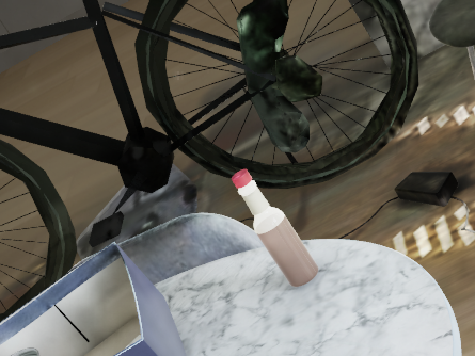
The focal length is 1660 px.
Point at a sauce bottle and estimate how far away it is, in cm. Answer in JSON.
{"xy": [284, 236], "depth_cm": 217.2}
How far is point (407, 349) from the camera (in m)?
1.921
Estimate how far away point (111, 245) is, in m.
2.299
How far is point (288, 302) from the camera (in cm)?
218.8
